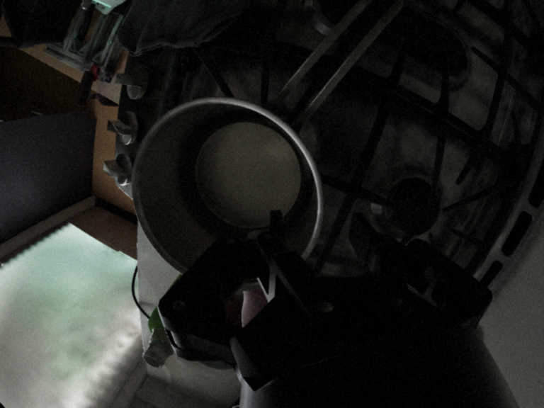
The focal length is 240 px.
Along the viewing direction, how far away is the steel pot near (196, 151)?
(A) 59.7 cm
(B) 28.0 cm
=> B
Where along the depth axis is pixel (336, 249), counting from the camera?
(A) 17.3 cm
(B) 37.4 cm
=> B
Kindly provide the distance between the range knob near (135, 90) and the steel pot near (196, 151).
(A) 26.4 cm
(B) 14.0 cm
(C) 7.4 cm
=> B
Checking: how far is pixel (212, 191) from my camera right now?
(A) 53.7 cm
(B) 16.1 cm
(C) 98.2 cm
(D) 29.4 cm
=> D
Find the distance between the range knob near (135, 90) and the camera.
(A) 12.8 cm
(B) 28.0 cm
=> B
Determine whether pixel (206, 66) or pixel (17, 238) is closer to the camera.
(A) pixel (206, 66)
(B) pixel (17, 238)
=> A
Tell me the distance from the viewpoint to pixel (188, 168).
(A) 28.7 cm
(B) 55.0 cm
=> A
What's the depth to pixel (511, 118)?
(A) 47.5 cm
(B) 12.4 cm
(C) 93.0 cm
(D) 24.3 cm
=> D
